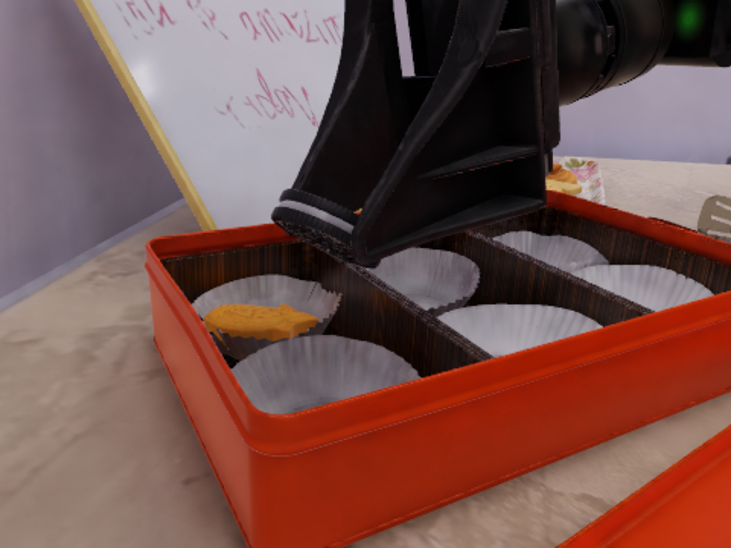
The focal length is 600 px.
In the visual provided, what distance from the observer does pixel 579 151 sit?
3.326 feet

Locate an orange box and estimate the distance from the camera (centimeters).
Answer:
[683, 350], 29.1 centimeters

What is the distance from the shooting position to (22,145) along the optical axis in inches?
17.54

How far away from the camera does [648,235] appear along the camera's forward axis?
0.418 metres

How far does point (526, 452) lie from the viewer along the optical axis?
0.838 ft

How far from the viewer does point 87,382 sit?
315 mm

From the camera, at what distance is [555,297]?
0.350m

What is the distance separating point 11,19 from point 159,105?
0.405ft

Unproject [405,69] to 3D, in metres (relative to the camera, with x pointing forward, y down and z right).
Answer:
(1.012, -0.344, 0.068)

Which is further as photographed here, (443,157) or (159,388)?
(159,388)

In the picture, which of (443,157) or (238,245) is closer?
(443,157)

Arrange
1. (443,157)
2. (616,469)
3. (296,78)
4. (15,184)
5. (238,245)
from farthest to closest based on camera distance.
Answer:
(296,78) → (15,184) → (238,245) → (616,469) → (443,157)

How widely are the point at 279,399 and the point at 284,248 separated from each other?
4.79 inches

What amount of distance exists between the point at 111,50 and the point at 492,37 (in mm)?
307

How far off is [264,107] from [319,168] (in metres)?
0.276

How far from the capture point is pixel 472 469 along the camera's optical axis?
0.242 meters

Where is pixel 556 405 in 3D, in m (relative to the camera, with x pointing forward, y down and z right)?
(0.255, 0.055, 0.080)

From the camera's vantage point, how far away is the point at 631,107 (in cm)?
97.5
